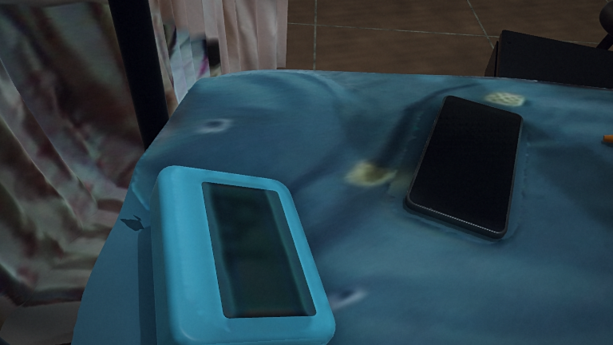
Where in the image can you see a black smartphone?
(471, 141)

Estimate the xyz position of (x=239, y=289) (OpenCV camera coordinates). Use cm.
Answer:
(-3.7, 6.4, 24.5)

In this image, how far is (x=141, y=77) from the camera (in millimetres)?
422

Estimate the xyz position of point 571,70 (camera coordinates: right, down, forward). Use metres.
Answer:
(0.523, -0.201, 0.881)

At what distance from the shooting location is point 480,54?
1.452m

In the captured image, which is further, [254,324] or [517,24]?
[517,24]

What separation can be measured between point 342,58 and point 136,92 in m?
1.029

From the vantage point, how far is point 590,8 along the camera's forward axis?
1.766m

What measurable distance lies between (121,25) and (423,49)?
123.3 centimetres

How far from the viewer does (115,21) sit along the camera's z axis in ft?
1.266

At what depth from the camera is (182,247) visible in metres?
0.249

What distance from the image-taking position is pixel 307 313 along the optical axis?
0.834 feet

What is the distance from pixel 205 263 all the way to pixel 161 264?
0.024 m

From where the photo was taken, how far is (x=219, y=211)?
0.282 metres

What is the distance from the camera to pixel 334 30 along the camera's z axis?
1513 mm

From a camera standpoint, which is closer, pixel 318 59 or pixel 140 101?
pixel 140 101

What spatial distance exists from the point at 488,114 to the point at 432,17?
1.329 meters
